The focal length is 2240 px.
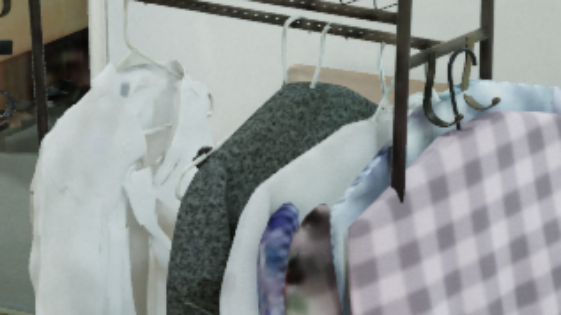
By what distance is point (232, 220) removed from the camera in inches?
119.55

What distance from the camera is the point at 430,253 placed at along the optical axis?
2977mm

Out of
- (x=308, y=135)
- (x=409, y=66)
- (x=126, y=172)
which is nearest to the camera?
(x=409, y=66)

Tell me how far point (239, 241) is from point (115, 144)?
379 millimetres

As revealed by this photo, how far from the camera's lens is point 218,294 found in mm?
3008

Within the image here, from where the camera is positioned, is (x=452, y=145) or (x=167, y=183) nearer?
(x=452, y=145)

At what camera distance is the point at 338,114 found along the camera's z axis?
3.100 m

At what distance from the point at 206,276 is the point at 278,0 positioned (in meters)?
0.382

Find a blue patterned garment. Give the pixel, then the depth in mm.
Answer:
(273, 303), 2925 mm

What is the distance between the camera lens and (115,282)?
3.312 m

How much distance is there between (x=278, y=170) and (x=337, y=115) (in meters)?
0.182

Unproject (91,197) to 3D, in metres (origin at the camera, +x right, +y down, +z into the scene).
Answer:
(-0.273, 0.057, 3.227)

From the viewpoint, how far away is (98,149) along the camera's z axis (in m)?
3.219

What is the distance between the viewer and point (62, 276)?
3.178m

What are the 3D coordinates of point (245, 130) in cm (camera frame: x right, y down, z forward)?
(-4.8, -3.7, 303.9)

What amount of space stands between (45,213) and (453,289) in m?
0.588

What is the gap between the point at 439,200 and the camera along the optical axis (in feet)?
9.746

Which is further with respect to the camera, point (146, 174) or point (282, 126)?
point (146, 174)
